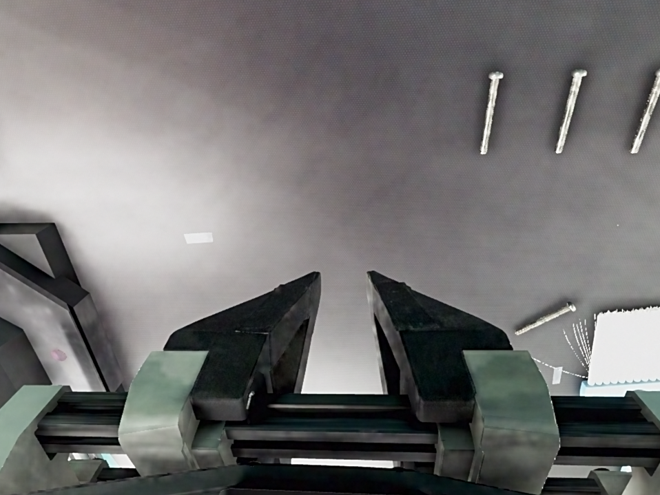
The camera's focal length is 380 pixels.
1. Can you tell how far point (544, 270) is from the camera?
~25.6 centimetres
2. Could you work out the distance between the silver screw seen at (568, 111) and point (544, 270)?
~10.3 centimetres
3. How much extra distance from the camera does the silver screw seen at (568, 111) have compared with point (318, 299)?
~4.2 centimetres
